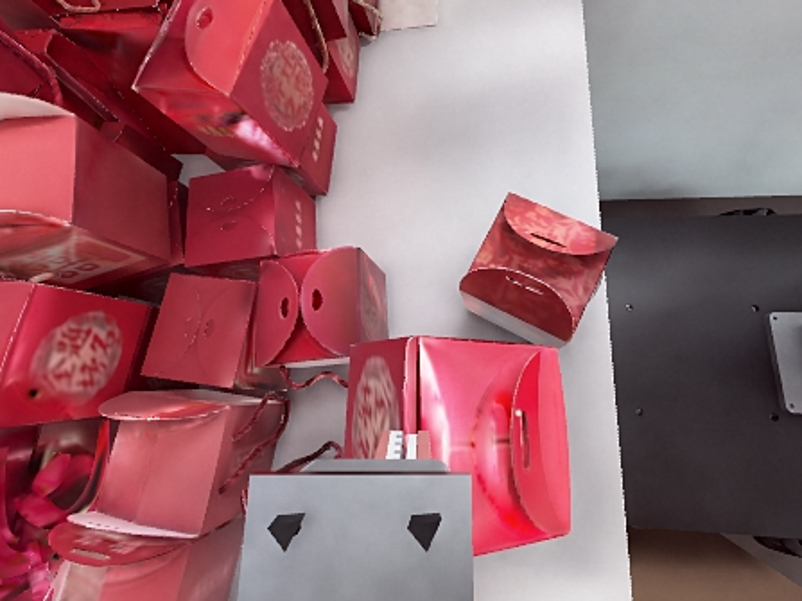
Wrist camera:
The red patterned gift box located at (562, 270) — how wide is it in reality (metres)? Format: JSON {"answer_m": 0.092}
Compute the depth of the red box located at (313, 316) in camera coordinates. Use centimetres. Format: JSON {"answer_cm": 31.0}
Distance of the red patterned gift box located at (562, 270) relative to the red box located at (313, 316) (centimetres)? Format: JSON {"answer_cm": 19.2}
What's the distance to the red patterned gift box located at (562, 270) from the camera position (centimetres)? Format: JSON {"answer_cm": 31.6}
